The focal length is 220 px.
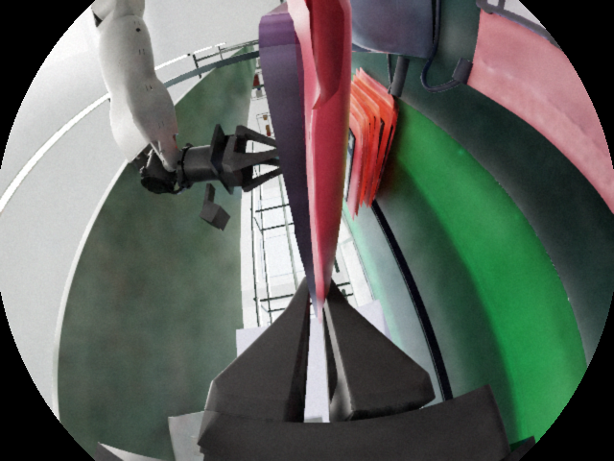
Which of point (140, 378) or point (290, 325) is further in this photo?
point (140, 378)

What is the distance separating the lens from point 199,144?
1.993 ft

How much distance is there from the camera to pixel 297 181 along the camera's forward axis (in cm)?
2.8

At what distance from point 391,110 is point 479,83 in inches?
8.10

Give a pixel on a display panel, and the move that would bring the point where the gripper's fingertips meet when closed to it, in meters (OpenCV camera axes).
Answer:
(279, 92), offset (-0.007, -0.040, -0.095)

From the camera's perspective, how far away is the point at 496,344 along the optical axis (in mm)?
171

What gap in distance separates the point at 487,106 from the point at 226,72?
4.846 feet

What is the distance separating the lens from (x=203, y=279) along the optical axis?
50.3 cm

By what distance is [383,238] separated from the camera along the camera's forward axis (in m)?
0.56

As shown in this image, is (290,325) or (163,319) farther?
(163,319)

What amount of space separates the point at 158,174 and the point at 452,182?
0.42m

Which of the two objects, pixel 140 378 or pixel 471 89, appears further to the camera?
pixel 140 378

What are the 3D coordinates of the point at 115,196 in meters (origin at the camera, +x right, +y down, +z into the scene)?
(-0.296, -0.053, 0.238)

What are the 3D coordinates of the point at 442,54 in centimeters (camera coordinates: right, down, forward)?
(16.6, -21.5, 16.3)

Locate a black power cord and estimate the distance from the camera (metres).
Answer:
(464, 70), 0.117 metres

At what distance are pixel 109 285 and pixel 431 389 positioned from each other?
0.34 metres

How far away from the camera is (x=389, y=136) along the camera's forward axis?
36.9 cm

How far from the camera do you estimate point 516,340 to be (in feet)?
0.45

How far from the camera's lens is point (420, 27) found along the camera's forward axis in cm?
14.8
